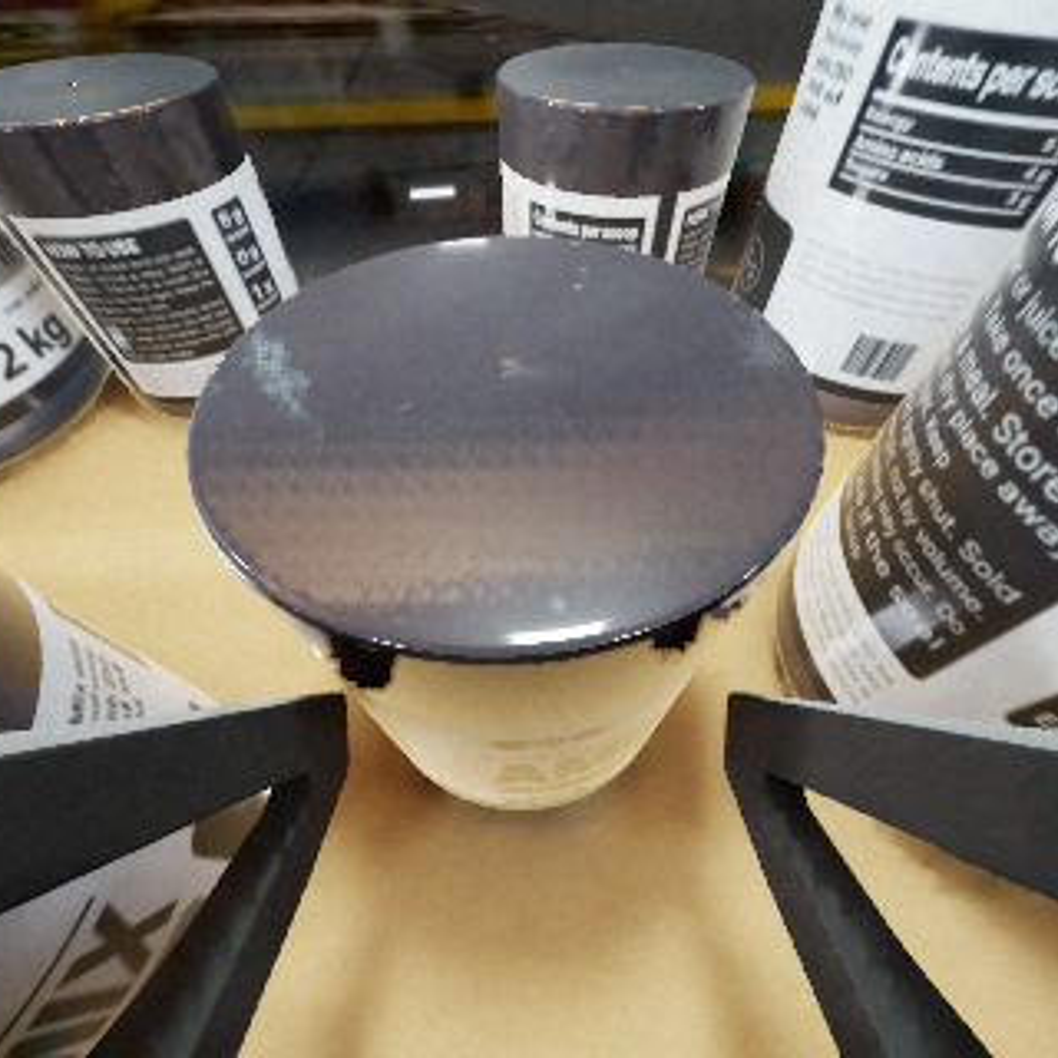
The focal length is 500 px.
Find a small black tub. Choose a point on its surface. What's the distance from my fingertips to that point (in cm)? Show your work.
Where the fingertips would meet: pixel (536, 731), depth ≈ 8.5 cm
Small black tub: pixel (206, 289), depth ≈ 19.4 cm
Ahead = object depth − fingertip depth = 19.4 − 8.5 = 10.9 cm
Right of the fingertips ≈ -12.8 cm
Down from the fingertips ≈ -12.8 cm
Total distance = √(ahead² + right² + down²) = √(10.9² + (-12.8)² + (-12.8)²) = 21.1 cm
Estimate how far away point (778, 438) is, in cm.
6.7
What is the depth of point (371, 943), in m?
0.124
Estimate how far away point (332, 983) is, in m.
0.120
